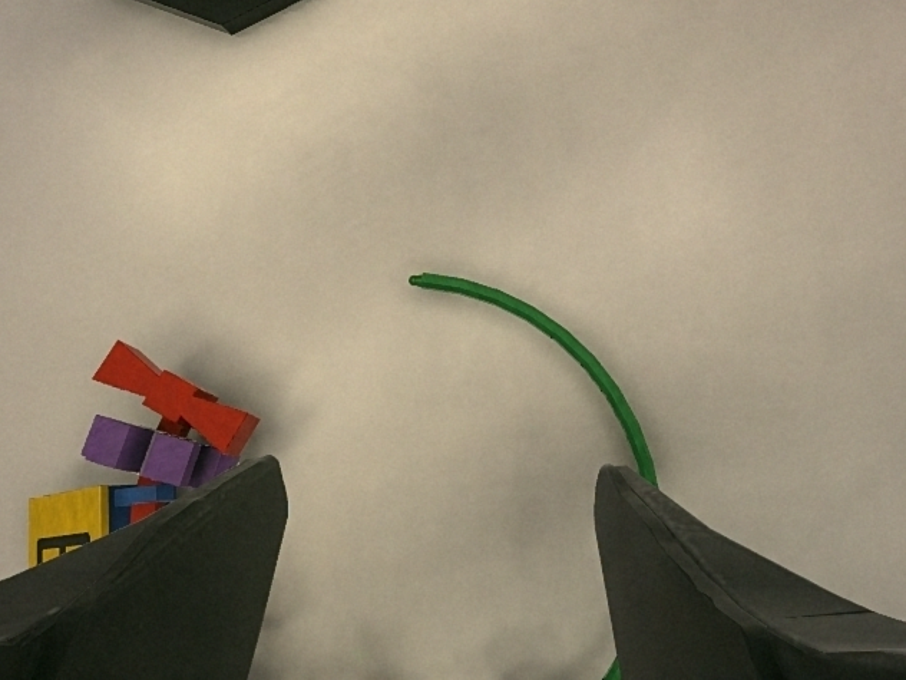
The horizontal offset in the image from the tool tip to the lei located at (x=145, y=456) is 3.5 in to the left.
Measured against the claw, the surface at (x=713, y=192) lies right.
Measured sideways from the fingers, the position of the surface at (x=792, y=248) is 4.2 in to the right.
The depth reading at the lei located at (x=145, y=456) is 9.2 in.
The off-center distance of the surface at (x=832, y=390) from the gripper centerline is 4.7 in to the right.
